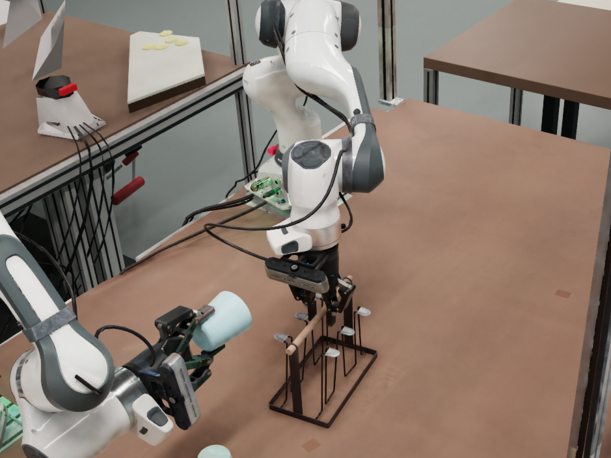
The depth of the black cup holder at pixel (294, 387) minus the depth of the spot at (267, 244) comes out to -0.55 meters.
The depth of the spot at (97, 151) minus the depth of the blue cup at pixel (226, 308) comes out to 1.33 meters.
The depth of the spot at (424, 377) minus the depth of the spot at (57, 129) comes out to -1.06 meters.
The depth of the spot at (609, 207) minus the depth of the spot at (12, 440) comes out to -0.55 meters.
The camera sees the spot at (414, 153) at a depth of 2.59 meters.
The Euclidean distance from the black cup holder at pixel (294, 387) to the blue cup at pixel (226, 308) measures 0.30 meters.
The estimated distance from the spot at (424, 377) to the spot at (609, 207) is 0.71 meters.
